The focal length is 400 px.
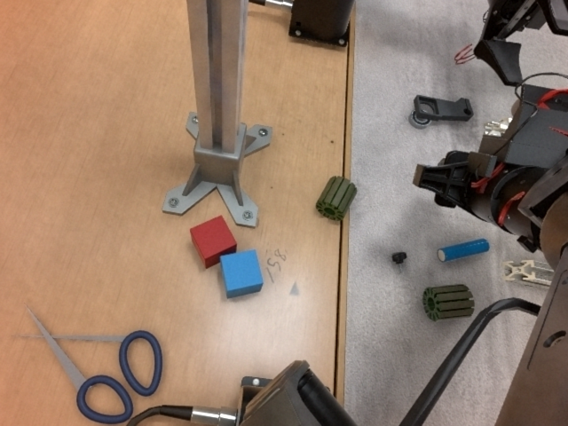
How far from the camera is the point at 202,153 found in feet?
1.500

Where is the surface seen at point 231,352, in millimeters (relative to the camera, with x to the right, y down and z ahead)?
(-58, 154, 445)

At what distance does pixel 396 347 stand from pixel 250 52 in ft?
1.541

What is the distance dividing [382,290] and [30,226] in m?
0.423

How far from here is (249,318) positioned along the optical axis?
463mm

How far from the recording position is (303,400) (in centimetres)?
28.5

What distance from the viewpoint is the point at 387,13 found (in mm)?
697

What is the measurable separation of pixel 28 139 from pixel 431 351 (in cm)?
56.0

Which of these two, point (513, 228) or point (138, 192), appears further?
point (138, 192)

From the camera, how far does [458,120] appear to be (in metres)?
0.610

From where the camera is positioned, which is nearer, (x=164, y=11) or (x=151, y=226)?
(x=151, y=226)

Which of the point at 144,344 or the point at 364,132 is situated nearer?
the point at 144,344

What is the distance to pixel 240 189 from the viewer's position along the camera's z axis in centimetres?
49.4

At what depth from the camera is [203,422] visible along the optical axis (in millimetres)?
382

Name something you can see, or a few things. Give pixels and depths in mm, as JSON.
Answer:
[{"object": "scissors", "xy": [82, 405], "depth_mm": 400}, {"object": "dark grey bracket plate", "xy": [456, 110], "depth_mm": 607}, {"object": "green ribbed cylinder", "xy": [337, 197], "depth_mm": 496}]

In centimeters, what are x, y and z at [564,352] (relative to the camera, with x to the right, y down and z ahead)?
(6.7, 3.3, 9.7)

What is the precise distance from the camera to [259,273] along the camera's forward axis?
444 millimetres

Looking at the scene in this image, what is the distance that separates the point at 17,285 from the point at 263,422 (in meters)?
0.338
